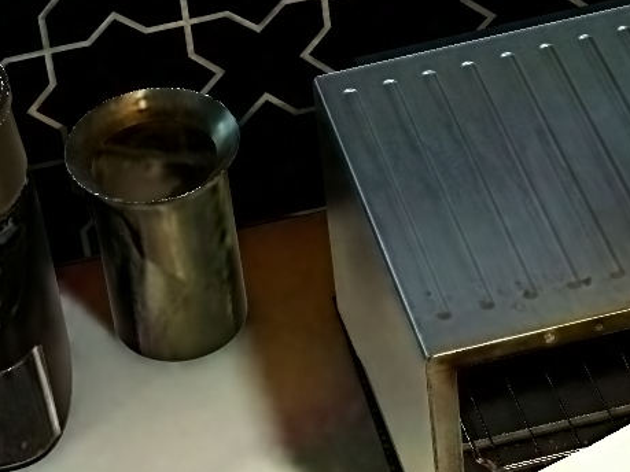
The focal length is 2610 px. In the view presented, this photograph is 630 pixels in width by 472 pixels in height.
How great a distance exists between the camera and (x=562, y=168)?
1754mm

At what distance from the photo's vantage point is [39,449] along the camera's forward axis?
1936mm

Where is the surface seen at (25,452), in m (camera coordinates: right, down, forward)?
(-0.215, 0.161, 1.929)

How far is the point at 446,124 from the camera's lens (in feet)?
5.905

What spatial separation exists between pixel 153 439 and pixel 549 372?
0.305 metres

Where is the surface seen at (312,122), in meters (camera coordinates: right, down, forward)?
(-0.002, -0.089, 2.065)

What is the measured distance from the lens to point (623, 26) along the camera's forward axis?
186.3 cm

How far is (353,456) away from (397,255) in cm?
26.5

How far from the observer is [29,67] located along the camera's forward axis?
6.464 ft

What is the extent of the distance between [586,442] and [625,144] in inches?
8.36

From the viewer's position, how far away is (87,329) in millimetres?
2048

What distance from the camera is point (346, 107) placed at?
1824 millimetres

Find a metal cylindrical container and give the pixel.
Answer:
(177, 220)

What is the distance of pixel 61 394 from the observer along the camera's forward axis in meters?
1.951
